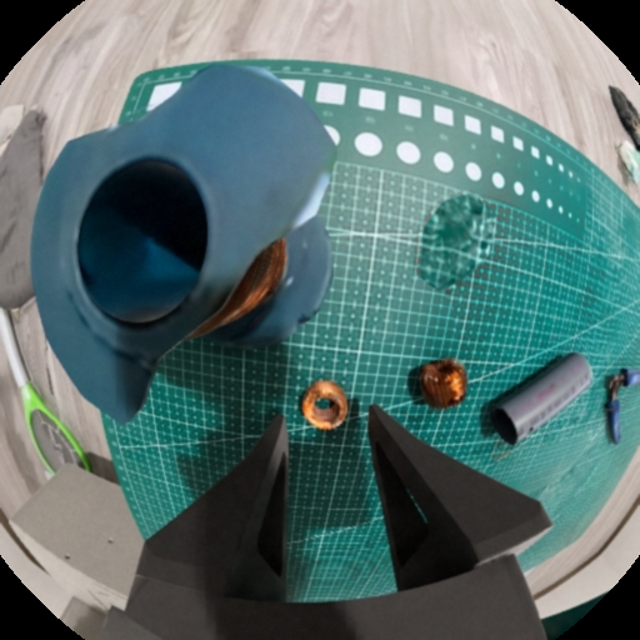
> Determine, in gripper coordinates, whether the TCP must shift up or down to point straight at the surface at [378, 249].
In the tool frame, pointing straight at the surface at [378, 249] requires the gripper to move up.
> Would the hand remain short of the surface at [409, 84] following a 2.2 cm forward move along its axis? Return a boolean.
true
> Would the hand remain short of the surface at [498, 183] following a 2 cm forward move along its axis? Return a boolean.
true
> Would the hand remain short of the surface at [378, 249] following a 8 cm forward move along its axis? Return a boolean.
false
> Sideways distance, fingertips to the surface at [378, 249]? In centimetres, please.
The horizontal offset in the image from the tool tip to the surface at [378, 249] is 2.3 cm to the right.
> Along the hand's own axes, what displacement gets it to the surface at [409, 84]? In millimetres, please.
The hand-frame displacement from the fingertips to the surface at [409, 84] is 43 mm to the right, 147 mm up and 51 mm forward.
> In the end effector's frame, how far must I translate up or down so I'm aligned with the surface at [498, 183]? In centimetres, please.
For the arm to point straight at the surface at [498, 183], its up/down shift in the tool frame is 10.0 cm up.
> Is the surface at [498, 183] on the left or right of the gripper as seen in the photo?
Relative to the gripper, the surface at [498, 183] is on the right.
